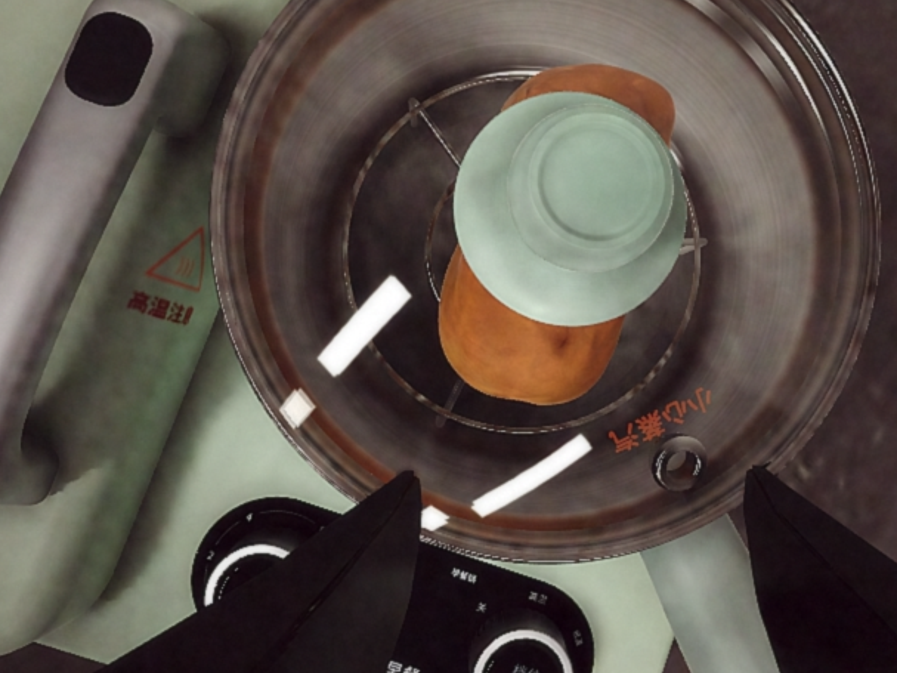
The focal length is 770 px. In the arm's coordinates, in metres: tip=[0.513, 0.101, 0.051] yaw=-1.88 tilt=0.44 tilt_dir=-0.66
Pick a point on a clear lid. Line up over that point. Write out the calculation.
Clear lid: pixel (512, 253)
Spot straight below the gripper: (548, 468)
Error right in the image: about -0.009 m
Error up in the image: about 0.045 m
Image right, in the arm's axes = (cos(yaw), sin(yaw)) = (cos(-1.88), sin(-1.88)) = (-0.304, -0.953)
Image up, in the arm's axes = (-sin(yaw), cos(yaw)) = (0.953, -0.304)
Move = error right * image right + error up * image up = -0.009 * (-0.304, -0.953) + 0.045 * (0.953, -0.304) = (0.046, -0.005) m
New position = tip + move = (0.513, 0.101) + (0.046, -0.005) = (0.559, 0.096) m
Length of the move = sqrt(0.046^2 + (-0.005)^2) = 0.046 m
Lined up to begin with (within 0.02 m)? 0.046 >= 0.02, so no
